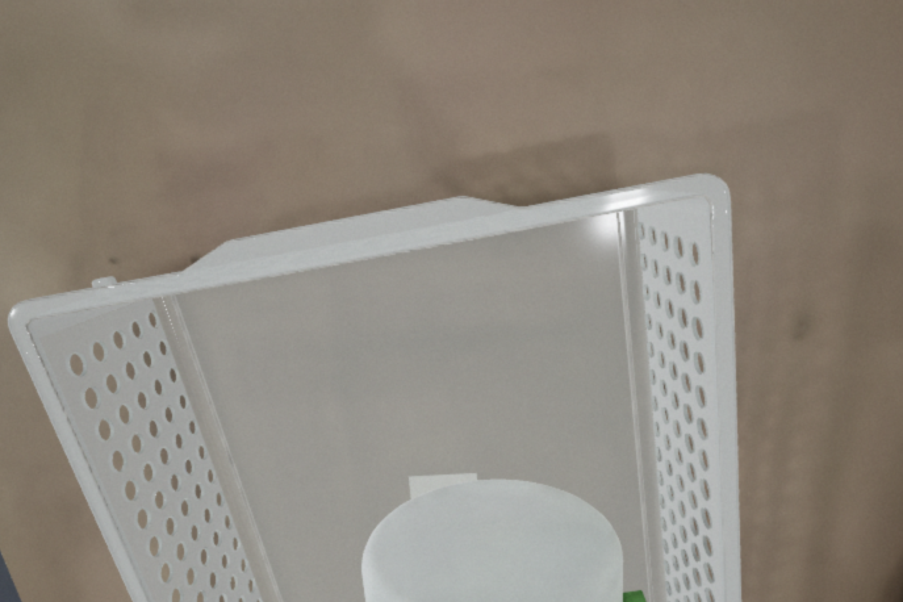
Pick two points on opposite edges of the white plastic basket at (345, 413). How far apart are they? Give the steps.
Actual size: about 21.4 cm
Edges: (88, 503), (737, 436)
Apparent size = sqrt((737 - 88)^2 + (503 - 436)^2) = 652 px
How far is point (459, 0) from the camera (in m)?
0.22
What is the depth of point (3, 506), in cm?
30.3
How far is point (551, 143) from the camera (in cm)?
24.1
